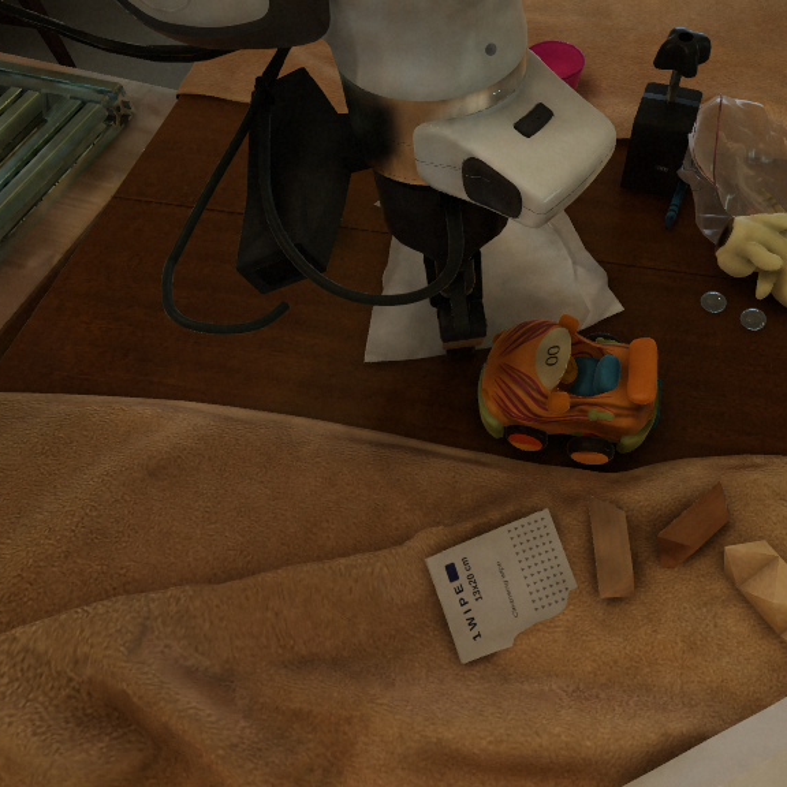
Operator: Find the true width of the white packet at pixel <528, 582>. [inches] Answer in JSON.
Robot: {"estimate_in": 3.1}
Operator: Quick one: depth of the black clamp at pixel <672, 103> in inches? Answer in JSON.
Robot: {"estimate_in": 20.7}
Operator: How far is the tan wooden block at pixel <610, 570> to the reddish-brown wooden block at pixel <675, 540> in inches? Answer in JSON.
Robot: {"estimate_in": 1.8}
